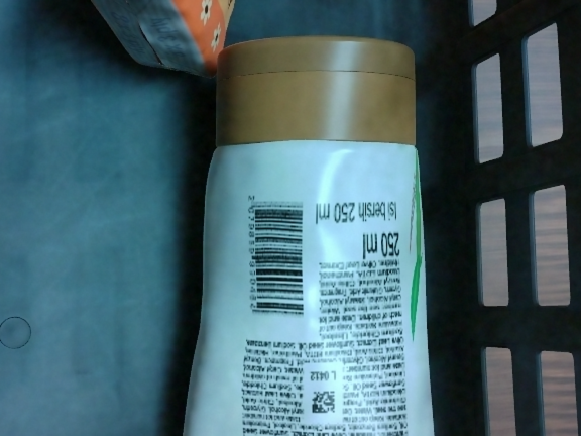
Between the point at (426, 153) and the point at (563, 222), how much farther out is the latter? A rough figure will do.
Roughly 4 centimetres.
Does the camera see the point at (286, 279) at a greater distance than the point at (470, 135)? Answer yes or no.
No.
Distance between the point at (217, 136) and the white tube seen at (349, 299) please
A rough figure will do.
5 centimetres
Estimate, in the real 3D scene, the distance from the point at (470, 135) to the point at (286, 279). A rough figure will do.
About 7 centimetres, straight-line.
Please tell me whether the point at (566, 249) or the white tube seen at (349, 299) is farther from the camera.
The point at (566, 249).
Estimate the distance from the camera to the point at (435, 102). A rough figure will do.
I'd say 24 centimetres.
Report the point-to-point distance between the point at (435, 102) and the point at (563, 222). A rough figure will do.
My estimate is 7 centimetres.
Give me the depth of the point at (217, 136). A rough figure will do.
Around 20 centimetres.
